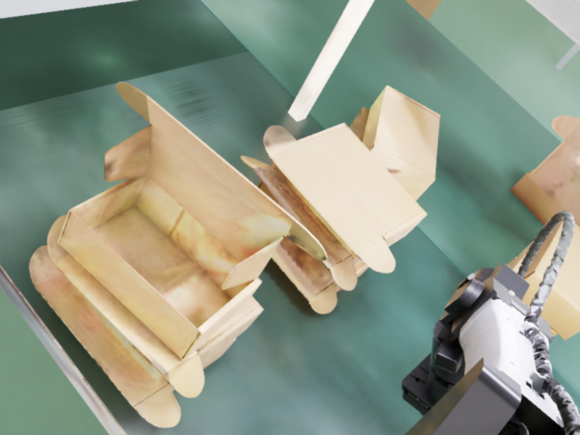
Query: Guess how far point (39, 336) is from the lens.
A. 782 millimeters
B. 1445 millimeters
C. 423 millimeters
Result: A.
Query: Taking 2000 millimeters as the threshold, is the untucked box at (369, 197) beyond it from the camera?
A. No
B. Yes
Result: A.
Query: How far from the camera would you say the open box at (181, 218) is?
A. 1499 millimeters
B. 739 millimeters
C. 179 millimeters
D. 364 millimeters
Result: B.
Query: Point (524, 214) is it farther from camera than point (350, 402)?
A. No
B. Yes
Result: B.
